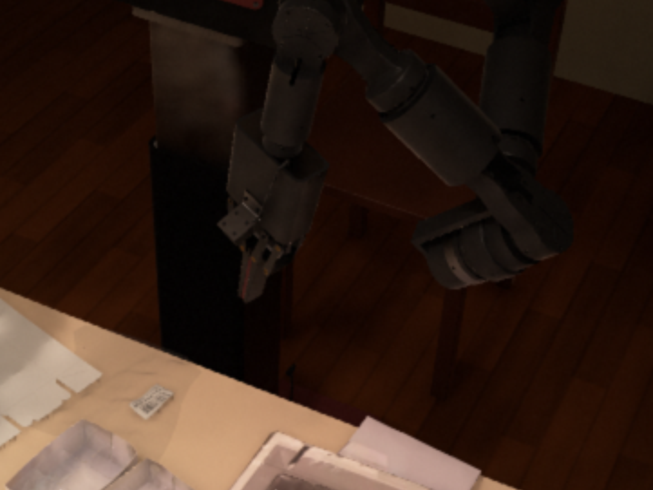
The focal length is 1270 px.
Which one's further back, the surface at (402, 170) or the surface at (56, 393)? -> The surface at (402, 170).
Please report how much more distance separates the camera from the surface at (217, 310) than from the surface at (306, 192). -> 81 cm.
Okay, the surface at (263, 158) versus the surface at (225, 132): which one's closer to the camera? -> The surface at (263, 158).
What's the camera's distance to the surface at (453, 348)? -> 245 cm.
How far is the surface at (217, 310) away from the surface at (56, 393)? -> 51 cm.
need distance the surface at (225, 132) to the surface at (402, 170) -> 66 cm.
